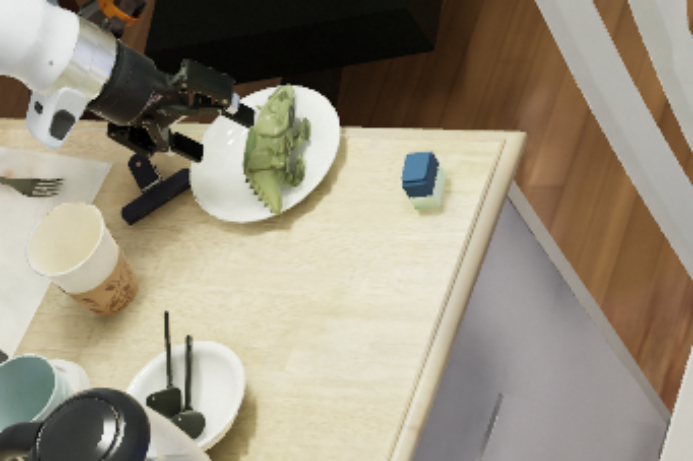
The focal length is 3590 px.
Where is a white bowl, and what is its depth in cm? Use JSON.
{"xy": [216, 384], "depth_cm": 359.4}
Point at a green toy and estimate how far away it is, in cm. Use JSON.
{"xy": [273, 163], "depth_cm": 369.7}
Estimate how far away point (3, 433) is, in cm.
339.6
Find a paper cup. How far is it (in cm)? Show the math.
Location: (84, 240)
Edge pixels: (42, 216), (129, 303)
Size in the image = √((129 − 42)² + (303 − 216)²) = 123 px
Actual size ≈ 12.9 cm
Distance from the camera = focal length × actual size ÷ size in the image = 3590 × 12.9 ÷ 123 = 376.5 cm
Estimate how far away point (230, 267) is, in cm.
369.9
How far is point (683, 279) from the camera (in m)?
4.622
